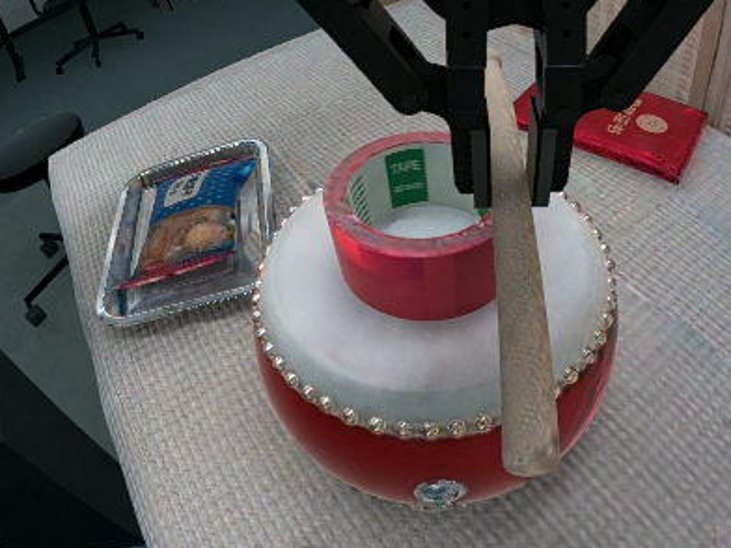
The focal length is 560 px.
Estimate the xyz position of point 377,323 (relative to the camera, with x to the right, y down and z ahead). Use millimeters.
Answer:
(6, 26, 291)

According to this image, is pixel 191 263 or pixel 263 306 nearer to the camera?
pixel 263 306

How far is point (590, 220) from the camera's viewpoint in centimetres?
33.2

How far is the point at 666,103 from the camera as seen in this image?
59.4 cm

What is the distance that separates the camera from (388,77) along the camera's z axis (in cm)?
16.5

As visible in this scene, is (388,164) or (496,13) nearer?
(496,13)

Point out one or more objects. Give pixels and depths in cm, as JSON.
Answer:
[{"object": "wooden drumstick", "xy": [513, 226], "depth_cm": 18.5}, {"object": "red tape roll", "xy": [457, 291], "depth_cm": 26.9}]

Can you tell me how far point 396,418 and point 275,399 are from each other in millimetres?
89

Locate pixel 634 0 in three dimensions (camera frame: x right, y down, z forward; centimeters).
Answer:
(8.7, -8.9, 15.0)

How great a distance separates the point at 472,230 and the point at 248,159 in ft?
1.38

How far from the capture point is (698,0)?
0.423 feet

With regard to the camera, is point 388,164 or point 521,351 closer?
point 521,351

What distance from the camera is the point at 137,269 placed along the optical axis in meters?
0.53

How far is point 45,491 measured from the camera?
1.606ft

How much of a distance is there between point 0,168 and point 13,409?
1090 mm

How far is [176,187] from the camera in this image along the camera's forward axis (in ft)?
1.91

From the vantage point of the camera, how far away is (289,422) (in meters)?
0.31

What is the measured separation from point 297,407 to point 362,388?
4.8 centimetres
